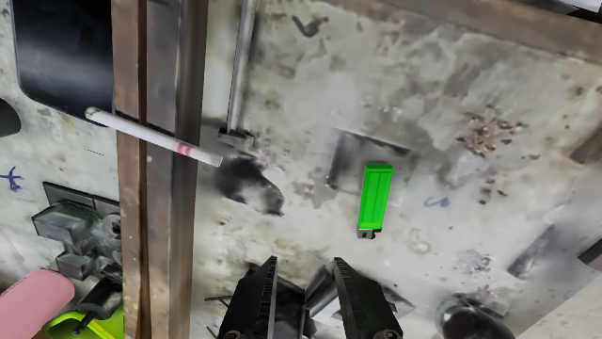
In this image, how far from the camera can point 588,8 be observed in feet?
0.764

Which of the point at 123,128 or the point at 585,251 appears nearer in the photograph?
the point at 123,128

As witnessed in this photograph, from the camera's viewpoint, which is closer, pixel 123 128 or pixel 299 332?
pixel 123 128

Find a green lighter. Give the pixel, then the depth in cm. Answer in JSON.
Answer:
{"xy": [375, 206], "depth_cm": 21.1}

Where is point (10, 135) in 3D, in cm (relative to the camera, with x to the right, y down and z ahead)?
(-26.2, -3.1, 21.1)

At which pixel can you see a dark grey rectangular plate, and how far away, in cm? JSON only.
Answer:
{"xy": [87, 241], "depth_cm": 25.9}

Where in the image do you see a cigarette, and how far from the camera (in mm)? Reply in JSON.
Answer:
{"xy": [103, 116], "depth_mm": 146}

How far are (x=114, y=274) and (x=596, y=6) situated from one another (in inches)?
23.48

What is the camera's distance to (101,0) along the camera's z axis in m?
0.150

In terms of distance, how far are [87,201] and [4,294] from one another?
18.6 centimetres

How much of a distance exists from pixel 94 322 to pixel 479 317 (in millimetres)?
440

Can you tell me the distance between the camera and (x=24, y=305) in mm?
281

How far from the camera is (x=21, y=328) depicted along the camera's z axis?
27.2 cm

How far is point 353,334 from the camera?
0.261ft

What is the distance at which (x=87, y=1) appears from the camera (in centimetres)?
15.1

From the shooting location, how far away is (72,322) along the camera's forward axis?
327mm

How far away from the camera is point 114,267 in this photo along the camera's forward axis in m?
0.288

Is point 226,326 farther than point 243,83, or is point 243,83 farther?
point 243,83

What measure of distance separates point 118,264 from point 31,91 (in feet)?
0.661

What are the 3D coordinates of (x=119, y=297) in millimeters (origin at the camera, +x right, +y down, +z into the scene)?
(-222, 156, 287)
